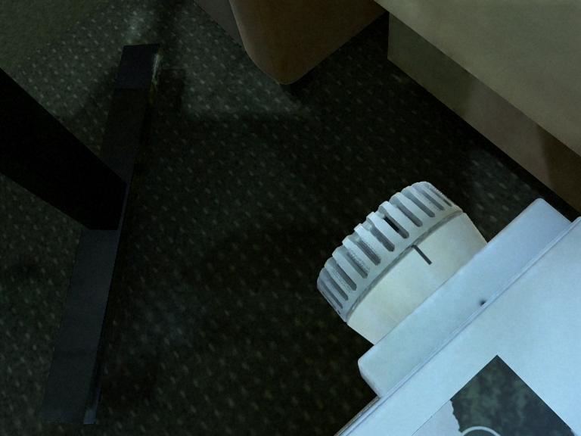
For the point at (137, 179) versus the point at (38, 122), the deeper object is the point at (137, 179).
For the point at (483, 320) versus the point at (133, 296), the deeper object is the point at (133, 296).
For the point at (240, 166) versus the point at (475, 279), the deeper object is the point at (240, 166).
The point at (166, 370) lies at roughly 29 in from the camera.
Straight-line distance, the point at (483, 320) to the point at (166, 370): 27 in.
